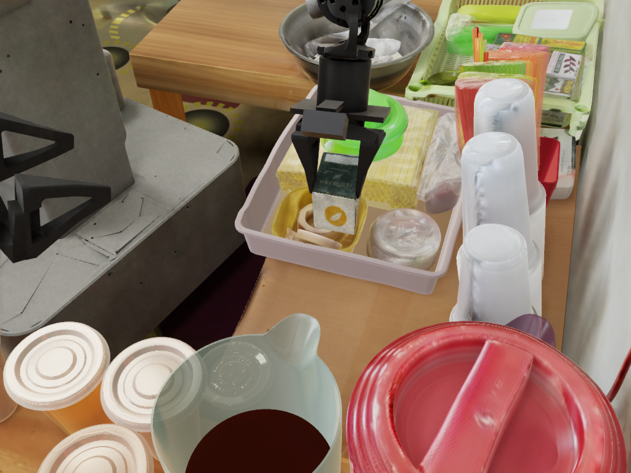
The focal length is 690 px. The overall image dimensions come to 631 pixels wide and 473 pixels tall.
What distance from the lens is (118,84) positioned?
4.141 ft

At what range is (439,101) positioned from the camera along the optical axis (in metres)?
1.135

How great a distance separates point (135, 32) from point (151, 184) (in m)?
1.052

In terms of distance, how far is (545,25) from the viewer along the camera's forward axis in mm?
1216

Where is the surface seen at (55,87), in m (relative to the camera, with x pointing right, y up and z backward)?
(-0.353, 0.202, -0.935)

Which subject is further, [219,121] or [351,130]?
[219,121]

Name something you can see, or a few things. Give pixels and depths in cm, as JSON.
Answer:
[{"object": "tea packet", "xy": [328, 201], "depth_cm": 79.9}]

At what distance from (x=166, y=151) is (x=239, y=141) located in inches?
17.54

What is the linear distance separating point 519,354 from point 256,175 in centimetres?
114.2

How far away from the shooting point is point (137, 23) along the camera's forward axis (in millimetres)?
2059

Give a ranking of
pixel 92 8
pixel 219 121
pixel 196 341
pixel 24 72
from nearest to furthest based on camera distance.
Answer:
1. pixel 24 72
2. pixel 196 341
3. pixel 219 121
4. pixel 92 8

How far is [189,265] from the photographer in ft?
3.848

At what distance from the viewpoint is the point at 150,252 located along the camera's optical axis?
1070 mm

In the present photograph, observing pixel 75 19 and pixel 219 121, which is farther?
pixel 219 121

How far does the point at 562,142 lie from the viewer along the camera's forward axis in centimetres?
105.7

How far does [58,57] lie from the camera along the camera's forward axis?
36.27 inches

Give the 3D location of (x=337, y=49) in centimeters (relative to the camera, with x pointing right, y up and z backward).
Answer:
(2.2, 19.2, -70.8)

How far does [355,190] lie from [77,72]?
44.9cm
